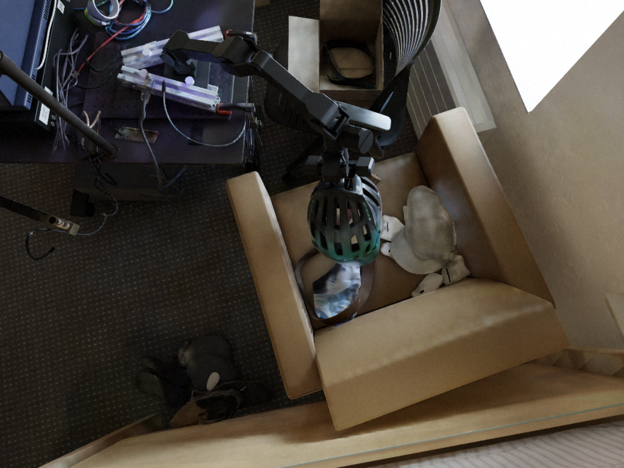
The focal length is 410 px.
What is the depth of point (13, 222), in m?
1.993
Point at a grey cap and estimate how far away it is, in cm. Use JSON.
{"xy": [416, 251], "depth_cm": 132.9}
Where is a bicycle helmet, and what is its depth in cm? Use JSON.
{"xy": [360, 195], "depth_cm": 111.7}
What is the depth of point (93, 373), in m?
1.816
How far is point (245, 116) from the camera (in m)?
1.247
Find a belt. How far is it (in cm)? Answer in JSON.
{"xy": [339, 317], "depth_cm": 124.9}
